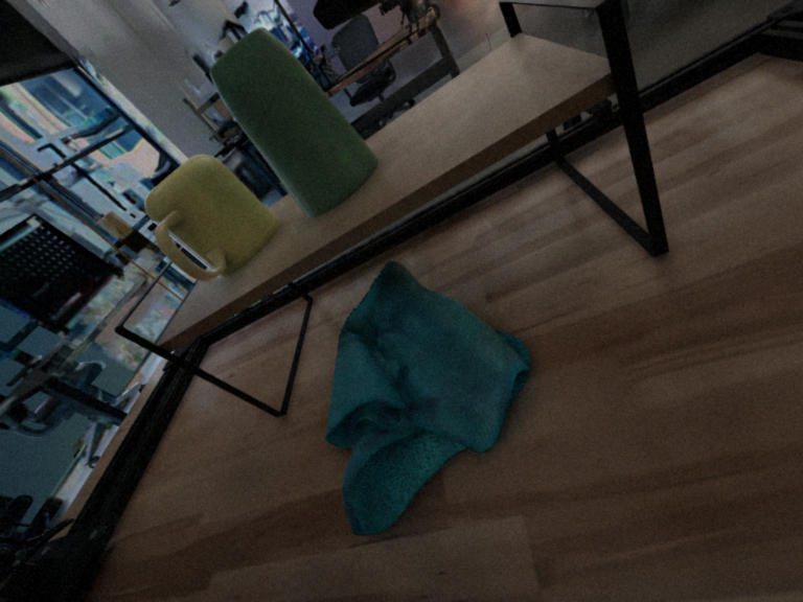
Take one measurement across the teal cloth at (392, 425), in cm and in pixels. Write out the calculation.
Actual size ≈ 16.2 cm
Endpoints: (344, 502), (466, 309)
Size in pixels = √((466 − 344)² + (502 − 309)²) = 228 px
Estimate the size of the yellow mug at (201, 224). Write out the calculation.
Actual size ≈ 9.5 cm
Endpoints: (168, 258), (242, 184)
Size in pixels = √((242 − 168)² + (258 − 184)²) = 105 px
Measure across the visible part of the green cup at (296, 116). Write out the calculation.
Actual size ≈ 6.8 cm
Endpoints: (257, 148), (325, 94)
Size in pixels = √((325 − 257)² + (148 − 94)²) = 87 px
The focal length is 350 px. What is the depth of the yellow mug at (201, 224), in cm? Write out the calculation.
Depth = focal length × actual size / size in pixels = 350 × 9.5 / 105 = 31.7 cm
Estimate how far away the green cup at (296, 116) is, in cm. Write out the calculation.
Depth = focal length × actual size / size in pixels = 350 × 6.8 / 87 = 27.4 cm
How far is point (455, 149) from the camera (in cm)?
23.6
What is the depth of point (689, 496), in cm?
17.6
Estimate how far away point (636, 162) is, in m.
0.219
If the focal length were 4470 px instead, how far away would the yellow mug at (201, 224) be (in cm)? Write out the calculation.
Depth = focal length × actual size / size in pixels = 4470 × 9.5 / 105 = 404.4 cm
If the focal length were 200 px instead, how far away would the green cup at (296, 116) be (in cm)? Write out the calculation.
Depth = focal length × actual size / size in pixels = 200 × 6.8 / 87 = 15.6 cm
